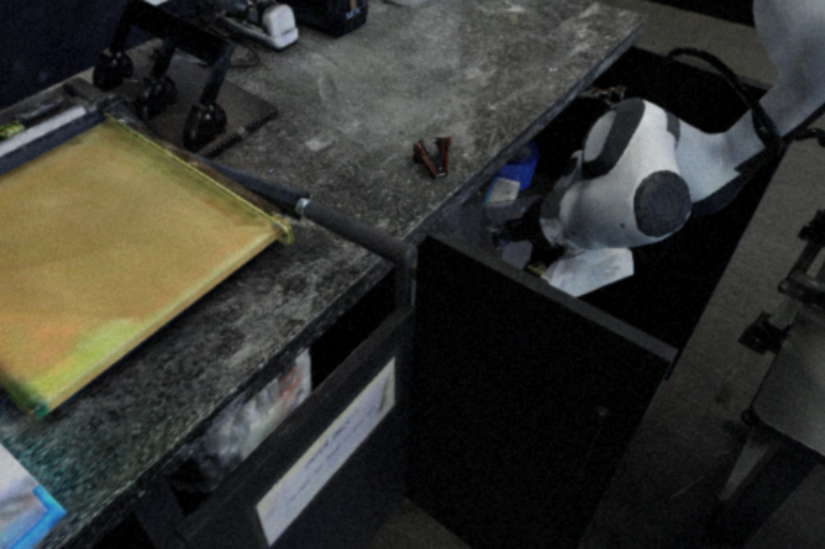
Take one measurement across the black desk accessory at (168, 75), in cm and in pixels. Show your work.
Physical size ≈ 25.8 cm
Edges: (109, 45), (264, 124)
Size in pixels = sqrt((264 - 109)^2 + (124 - 45)^2) = 174 px
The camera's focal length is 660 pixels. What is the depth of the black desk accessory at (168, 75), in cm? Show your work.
Distance = focal length * physical size / size in pixels = 660 * 25.8 / 174 = 97.9 cm
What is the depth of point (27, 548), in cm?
50.5
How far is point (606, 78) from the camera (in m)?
1.19
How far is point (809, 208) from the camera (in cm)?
200.4
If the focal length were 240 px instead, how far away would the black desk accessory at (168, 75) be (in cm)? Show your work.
Distance = focal length * physical size / size in pixels = 240 * 25.8 / 174 = 35.6 cm
